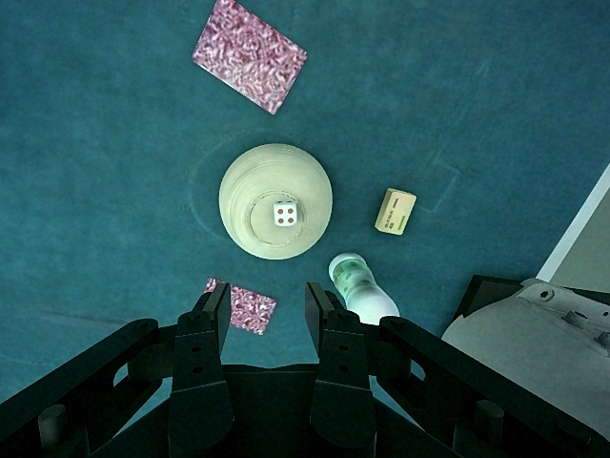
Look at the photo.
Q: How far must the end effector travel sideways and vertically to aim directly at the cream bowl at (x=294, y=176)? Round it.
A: Slide 0.02 meters to the right and 0.07 meters up.
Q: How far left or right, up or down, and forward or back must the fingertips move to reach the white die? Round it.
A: 0.01 meters to the right, 0.04 meters up and 0.07 meters forward in the hand's frame.
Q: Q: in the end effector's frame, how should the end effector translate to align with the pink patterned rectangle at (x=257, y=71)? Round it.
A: Adjust 0.01 meters to the left and 0.16 meters up.
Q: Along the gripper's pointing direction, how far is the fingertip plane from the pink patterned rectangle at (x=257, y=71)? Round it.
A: Looks like 0.12 meters.
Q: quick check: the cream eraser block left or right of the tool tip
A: Easy: right.
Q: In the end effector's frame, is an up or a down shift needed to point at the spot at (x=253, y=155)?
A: To aim directly at the spot at (x=253, y=155), the end effector must shift, in its own frame, up.
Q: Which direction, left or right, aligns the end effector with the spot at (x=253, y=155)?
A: For the spot at (x=253, y=155), it's left.
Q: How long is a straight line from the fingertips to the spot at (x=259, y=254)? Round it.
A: 0.11 meters, roughly.
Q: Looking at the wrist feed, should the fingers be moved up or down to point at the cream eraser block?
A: Nudge it up.
